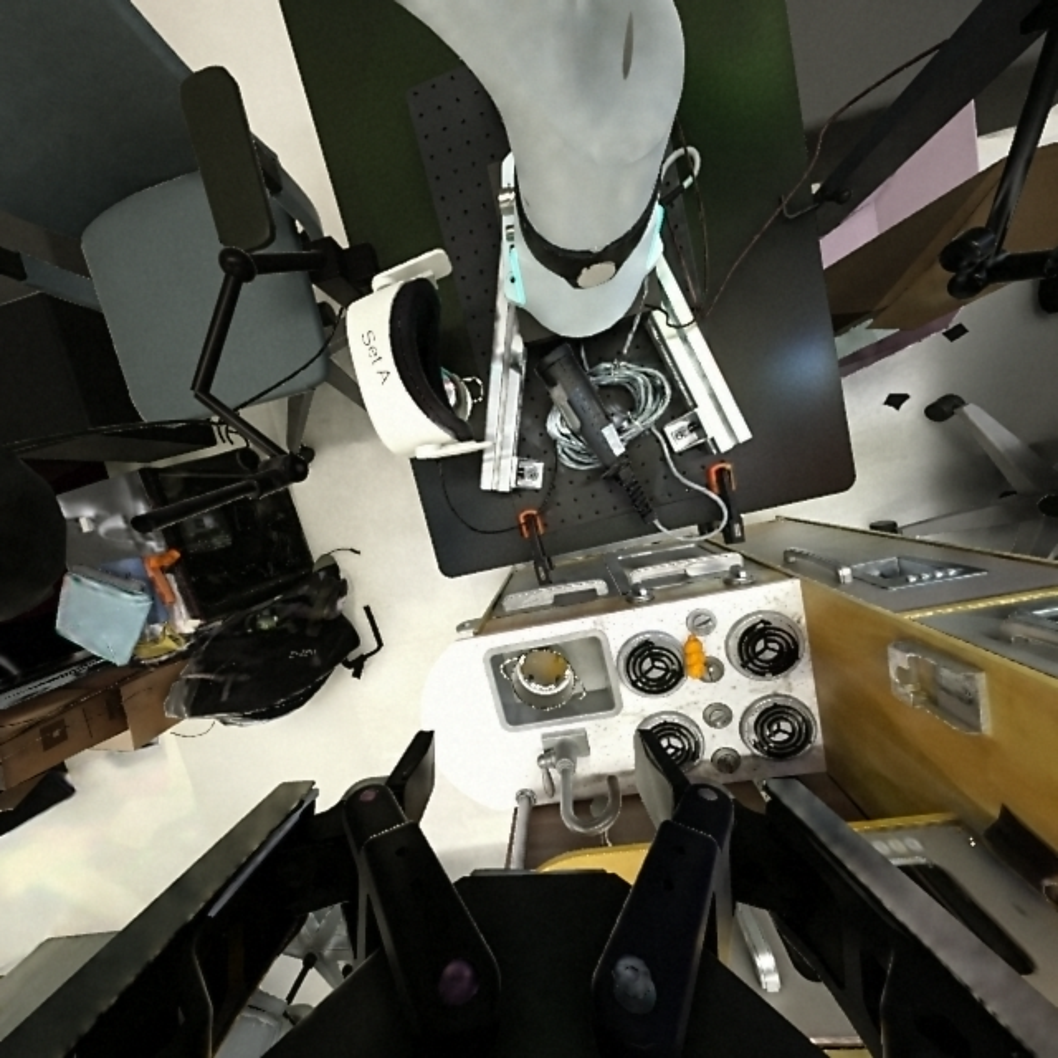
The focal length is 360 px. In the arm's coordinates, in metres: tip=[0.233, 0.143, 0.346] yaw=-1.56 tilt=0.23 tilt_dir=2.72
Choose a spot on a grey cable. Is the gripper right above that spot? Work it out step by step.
Grey cable: pixel (600, 372)
Going straight down, the gripper lands at: (556, 553)
Offset right in the picture ≈ 0.055 m
Offset up in the picture ≈ 0.244 m
Picture right, in the arm's axes = (cos(yaw), sin(yaw)) = (cos(-1.56), sin(-1.56)) = (0.011, -1.000)
Picture up, in the arm's axes = (-sin(yaw), cos(yaw)) = (1.000, 0.011)
Move = offset right × picture right + offset up × picture up = 0.055 × (0.011, -1.000) + 0.244 × (1.000, 0.011) = (0.245, -0.052) m
Goal = tip + move = (0.233, 0.143) + (0.245, -0.052) = (0.478, 0.091) m
Distance to move = √(0.245² + (-0.052)²) = 0.250 m
Lined up (within 0.02 m)? 0.250 ≥ 0.02, so no
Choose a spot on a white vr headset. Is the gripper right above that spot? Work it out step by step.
White vr headset: pixel (404, 305)
Going straight down, the gripper lands at: (556, 553)
Offset right in the picture ≈ -0.153 m
Offset up in the picture ≈ 0.283 m
Picture right, in the arm's axes = (cos(yaw), sin(yaw)) = (cos(-1.56), sin(-1.56)) = (0.011, -1.000)
Picture up, in the arm's axes = (-sin(yaw), cos(yaw)) = (1.000, 0.011)
Move = offset right × picture right + offset up × picture up = -0.153 × (0.011, -1.000) + 0.283 × (1.000, 0.011) = (0.281, 0.156) m
Goal = tip + move = (0.233, 0.143) + (0.281, 0.156) = (0.514, 0.299) m
Distance to move = √(0.281² + 0.156²) = 0.321 m
Lined up (within 0.02 m)? 0.321 ≥ 0.02, so no
